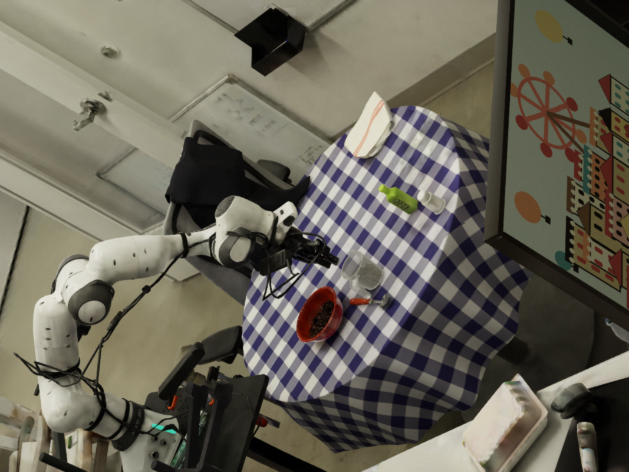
Can you tell me which is farther away, the dark grey gadget at pixel x=563, y=405 or the red bowl at pixel x=302, y=320?
Farther: the red bowl
Could you estimate how far the white shaker bottle at pixel x=426, y=196 is from the camera, in meters?
Close to 4.00 metres.
Which is farther away in this picture, the white towel at pixel x=370, y=138 or point x=252, y=14?
Looks like point x=252, y=14.
Where along the depth axis is the green bottle at pixel x=397, y=196, counting from the camera, in meters?
The depth is 4.09 metres.
In terms of distance to the camera, which is greater: the clear measuring cup at pixel x=350, y=271 or point x=482, y=73?
It would be point x=482, y=73.
Tell me the distance from the viewpoint to point x=552, y=335. (in meters)
The depth is 4.61 metres.
